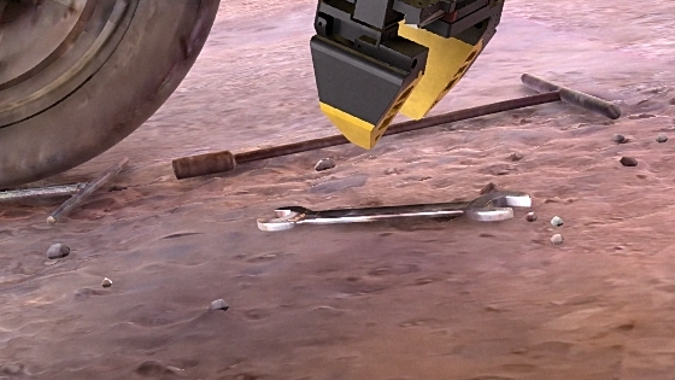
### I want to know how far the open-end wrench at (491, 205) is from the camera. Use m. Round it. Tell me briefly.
Approximately 1.0 m.

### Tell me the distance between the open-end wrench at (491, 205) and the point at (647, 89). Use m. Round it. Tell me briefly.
approx 0.3 m

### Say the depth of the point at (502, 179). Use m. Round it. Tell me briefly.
I'd say 1.1 m.

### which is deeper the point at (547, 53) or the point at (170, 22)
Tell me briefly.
Probably the point at (547, 53).

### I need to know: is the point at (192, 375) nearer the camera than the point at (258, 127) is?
Yes

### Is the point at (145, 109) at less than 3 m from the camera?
Yes

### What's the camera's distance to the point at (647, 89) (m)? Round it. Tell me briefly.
It's roughly 1.2 m from the lens.

